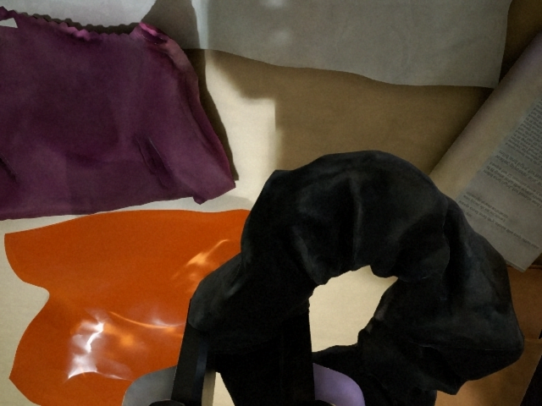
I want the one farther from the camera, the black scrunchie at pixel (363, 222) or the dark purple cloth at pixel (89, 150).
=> the dark purple cloth
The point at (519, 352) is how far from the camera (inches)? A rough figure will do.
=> 5in
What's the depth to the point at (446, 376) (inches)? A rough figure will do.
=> 5in
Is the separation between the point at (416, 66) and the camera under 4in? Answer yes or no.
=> no
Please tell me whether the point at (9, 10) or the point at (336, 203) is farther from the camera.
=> the point at (9, 10)
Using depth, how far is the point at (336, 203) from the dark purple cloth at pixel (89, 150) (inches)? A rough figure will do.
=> 5in
